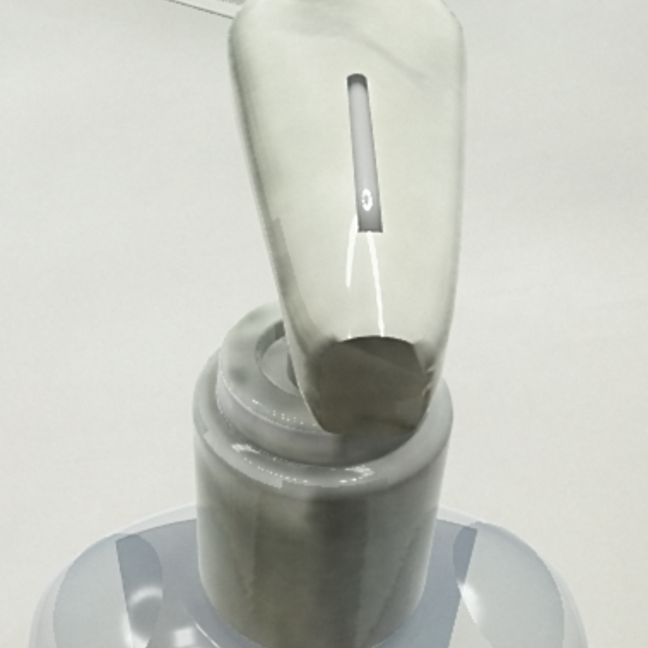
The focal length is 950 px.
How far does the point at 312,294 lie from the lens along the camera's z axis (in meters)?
0.05

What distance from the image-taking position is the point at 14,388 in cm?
28.9

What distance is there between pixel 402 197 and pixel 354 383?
1.1 centimetres

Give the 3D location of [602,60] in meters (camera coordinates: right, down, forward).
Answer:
(0.133, -0.126, 0.477)

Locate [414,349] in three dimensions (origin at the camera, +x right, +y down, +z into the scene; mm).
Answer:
(4, 1, 46)

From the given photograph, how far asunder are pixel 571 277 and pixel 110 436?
0.17 meters

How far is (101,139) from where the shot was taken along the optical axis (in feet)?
1.34

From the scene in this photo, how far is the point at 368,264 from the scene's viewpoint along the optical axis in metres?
0.05

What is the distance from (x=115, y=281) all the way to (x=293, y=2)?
0.27m

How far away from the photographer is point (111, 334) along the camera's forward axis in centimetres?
31.0

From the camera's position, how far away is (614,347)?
315 millimetres

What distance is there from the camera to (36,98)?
17.11 inches

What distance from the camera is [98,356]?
0.30 m

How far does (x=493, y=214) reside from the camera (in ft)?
1.22

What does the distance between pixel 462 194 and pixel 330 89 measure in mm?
11

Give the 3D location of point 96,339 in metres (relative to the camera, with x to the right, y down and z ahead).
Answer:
(-0.075, 0.005, 0.308)

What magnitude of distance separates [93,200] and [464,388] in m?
0.17
